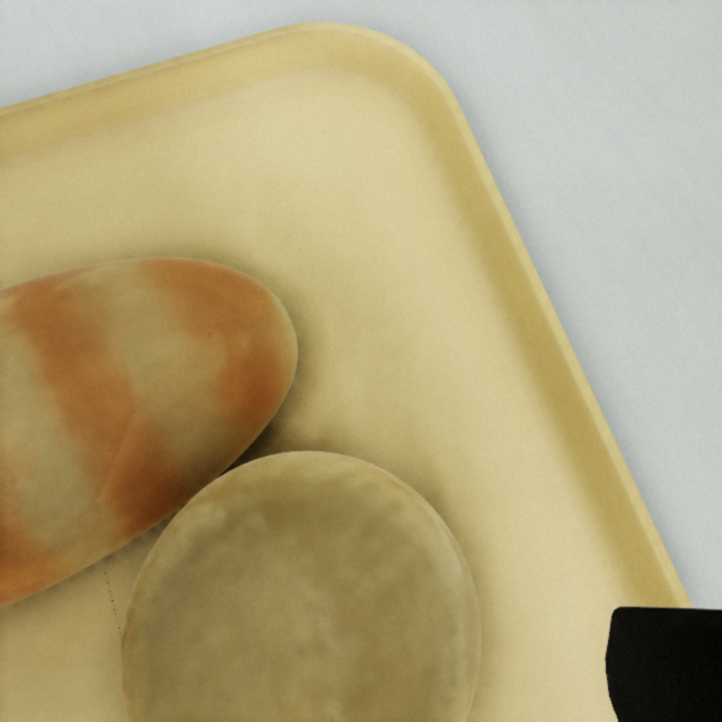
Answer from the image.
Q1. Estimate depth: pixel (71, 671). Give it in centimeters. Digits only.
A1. 13.4

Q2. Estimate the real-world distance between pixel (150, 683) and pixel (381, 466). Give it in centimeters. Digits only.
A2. 6.4

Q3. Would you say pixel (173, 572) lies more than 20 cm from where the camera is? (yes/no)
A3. No

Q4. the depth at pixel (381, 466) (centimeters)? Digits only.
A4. 14.5

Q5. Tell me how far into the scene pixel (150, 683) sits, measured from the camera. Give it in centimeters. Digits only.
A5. 10.0

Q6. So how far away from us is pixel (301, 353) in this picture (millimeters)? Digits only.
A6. 152

